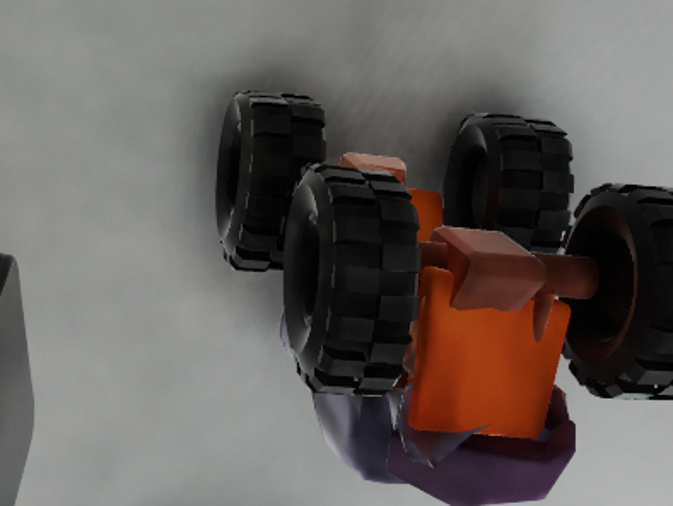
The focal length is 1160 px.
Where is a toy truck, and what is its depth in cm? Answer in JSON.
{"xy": [433, 351], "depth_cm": 14.1}
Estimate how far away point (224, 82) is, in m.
0.184
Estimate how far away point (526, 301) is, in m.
0.144
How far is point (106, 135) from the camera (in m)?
0.184
